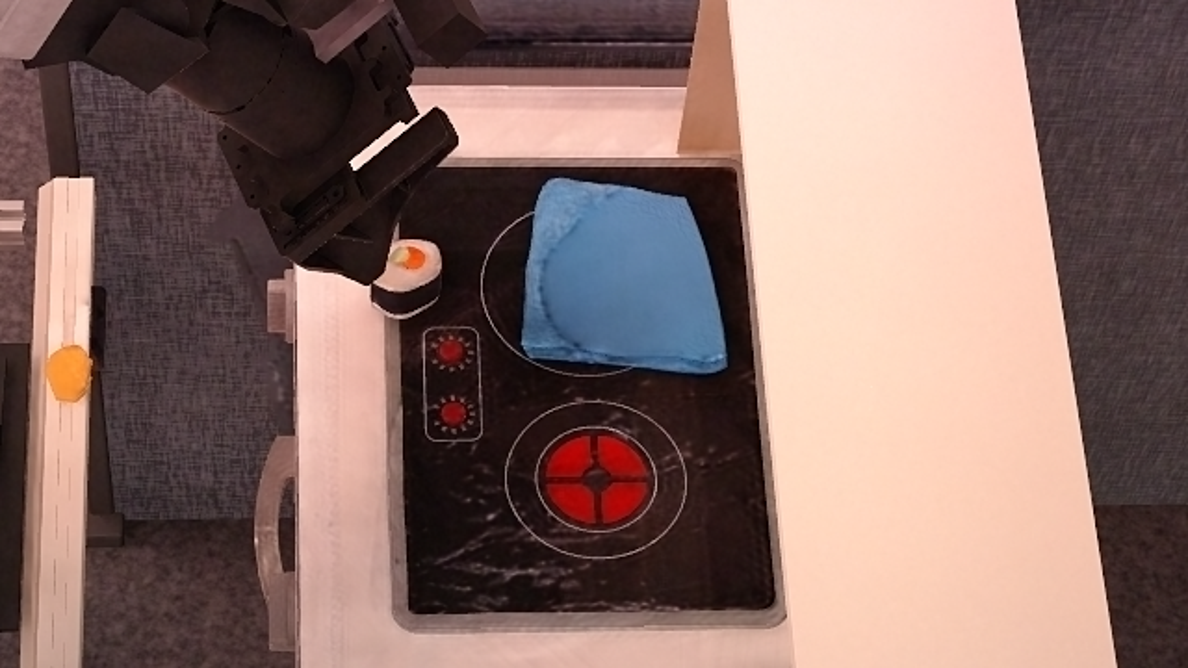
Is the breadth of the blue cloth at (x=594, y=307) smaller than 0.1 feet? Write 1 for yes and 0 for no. 0
